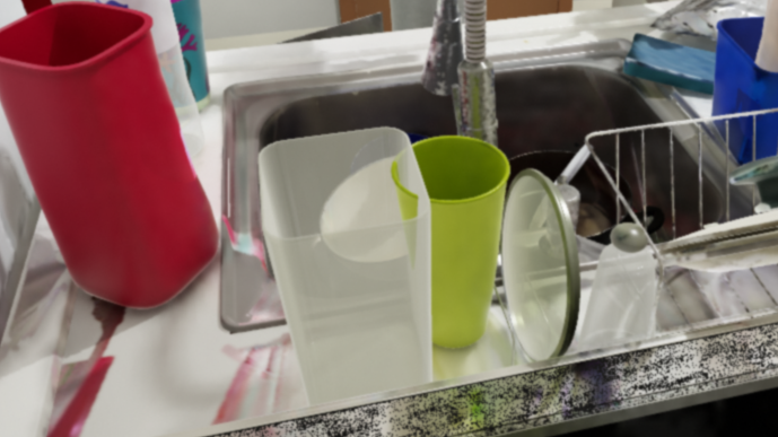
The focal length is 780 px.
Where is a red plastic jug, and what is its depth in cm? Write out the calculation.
Location: (140, 209)
Opposite edges: (19, 152), (168, 90)
Size in pixels = sqrt((168 - 19)^2 + (152 - 90)^2) = 161 px
True size: about 10.9 cm
Depth = focal length * true size / size in pixels = 780 * 10.9 / 161 = 52.8 cm
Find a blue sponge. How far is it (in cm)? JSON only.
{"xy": [645, 57], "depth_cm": 90.0}
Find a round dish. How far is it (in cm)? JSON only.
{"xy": [742, 248], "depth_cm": 50.2}
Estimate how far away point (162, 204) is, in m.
0.588
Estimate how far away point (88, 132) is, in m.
0.521
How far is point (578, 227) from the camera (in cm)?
91.2
